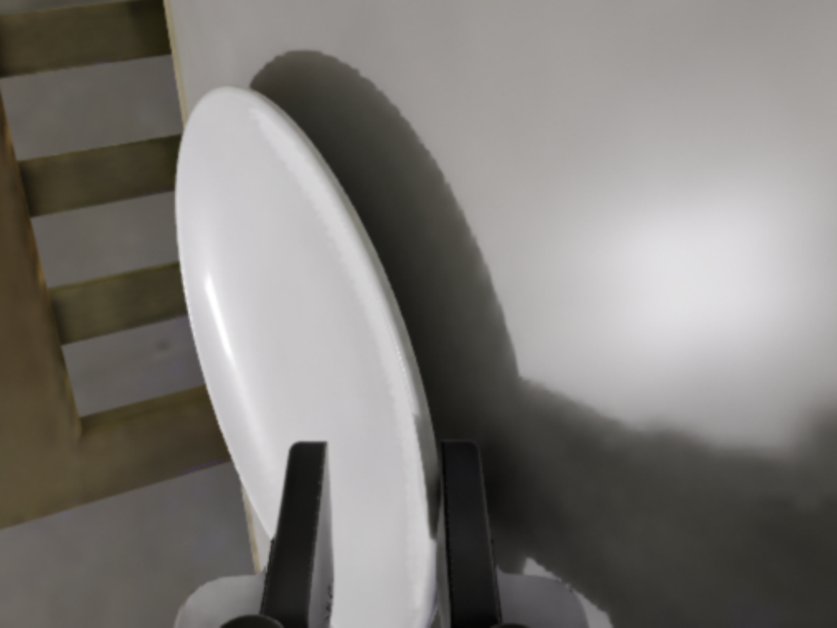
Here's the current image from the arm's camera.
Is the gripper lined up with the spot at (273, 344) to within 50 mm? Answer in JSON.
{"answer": true}

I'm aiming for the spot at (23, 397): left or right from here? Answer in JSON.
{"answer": "left"}

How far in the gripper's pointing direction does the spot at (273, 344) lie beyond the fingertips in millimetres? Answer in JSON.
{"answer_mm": 72}

